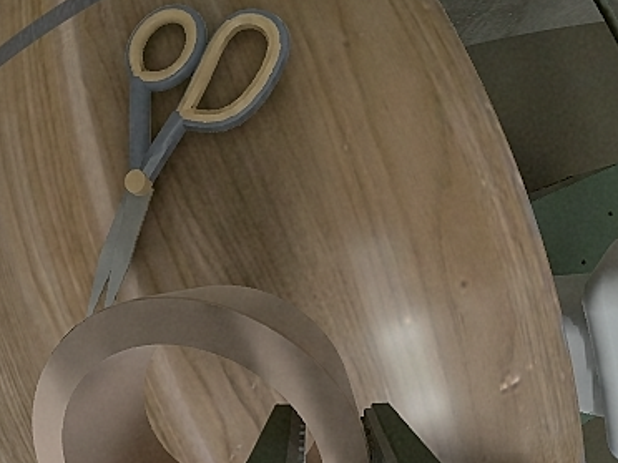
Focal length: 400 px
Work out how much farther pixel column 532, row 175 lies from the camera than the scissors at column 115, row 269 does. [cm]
84.7 cm
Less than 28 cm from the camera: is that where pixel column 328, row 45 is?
yes
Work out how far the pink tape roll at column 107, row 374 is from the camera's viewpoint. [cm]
8.8 cm
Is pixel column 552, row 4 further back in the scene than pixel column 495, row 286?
yes
